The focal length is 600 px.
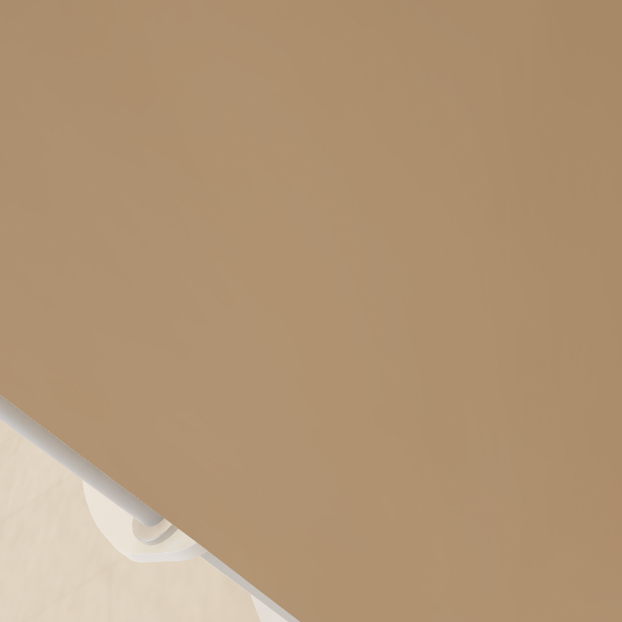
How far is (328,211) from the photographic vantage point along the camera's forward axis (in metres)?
0.251

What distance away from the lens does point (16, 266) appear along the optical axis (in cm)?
22.6

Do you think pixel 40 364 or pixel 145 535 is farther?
pixel 145 535

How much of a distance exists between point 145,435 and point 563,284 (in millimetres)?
222

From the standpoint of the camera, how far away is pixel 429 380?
317 millimetres

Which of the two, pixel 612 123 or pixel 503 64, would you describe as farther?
pixel 612 123

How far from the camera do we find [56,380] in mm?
256

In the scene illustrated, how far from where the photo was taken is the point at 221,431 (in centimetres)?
29.6

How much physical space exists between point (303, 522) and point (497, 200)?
208 millimetres

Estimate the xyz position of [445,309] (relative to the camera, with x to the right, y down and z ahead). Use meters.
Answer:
(0.066, -0.001, 0.295)

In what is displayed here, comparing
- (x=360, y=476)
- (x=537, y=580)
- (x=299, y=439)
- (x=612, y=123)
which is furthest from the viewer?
(x=537, y=580)

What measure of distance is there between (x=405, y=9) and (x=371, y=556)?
1.023 feet

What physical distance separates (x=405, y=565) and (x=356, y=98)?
11.92 inches

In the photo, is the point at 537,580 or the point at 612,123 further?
the point at 537,580

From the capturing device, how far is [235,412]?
29.3cm

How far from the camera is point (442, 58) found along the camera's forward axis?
230 mm

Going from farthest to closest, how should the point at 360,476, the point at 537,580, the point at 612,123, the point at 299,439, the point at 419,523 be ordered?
the point at 537,580
the point at 419,523
the point at 360,476
the point at 299,439
the point at 612,123

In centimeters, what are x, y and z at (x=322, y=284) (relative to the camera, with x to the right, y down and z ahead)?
(0.5, -1.2, 26.8)

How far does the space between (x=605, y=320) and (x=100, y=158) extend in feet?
0.889

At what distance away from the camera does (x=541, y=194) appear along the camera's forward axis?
0.905ft

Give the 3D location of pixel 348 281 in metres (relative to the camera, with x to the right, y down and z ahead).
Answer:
(0.017, -0.013, 0.271)

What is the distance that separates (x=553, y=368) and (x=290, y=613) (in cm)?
22.6

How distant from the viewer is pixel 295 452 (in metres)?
0.317
